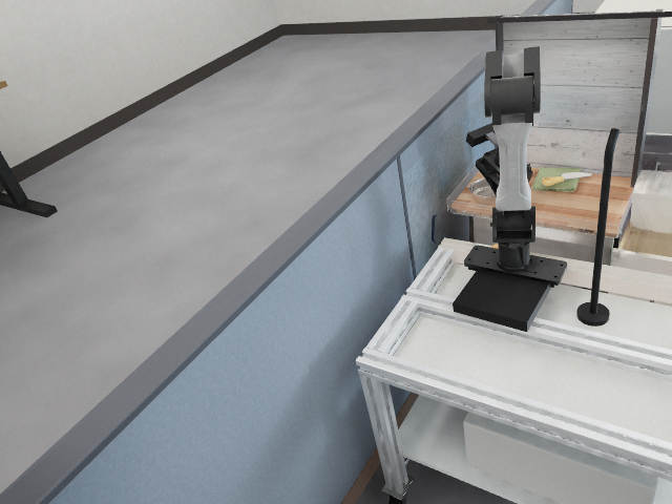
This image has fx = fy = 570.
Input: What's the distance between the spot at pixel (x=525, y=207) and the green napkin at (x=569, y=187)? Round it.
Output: Roughly 38cm.
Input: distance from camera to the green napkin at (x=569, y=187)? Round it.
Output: Roughly 140cm.
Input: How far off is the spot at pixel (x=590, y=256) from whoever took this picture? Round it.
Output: Roughly 132cm.
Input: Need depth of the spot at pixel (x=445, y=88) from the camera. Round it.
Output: Roughly 150cm.
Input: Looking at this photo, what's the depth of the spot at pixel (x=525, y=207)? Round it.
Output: Roughly 109cm.
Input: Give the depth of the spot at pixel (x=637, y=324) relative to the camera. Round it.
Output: Roughly 108cm.
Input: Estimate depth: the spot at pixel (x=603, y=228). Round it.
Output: Roughly 99cm.
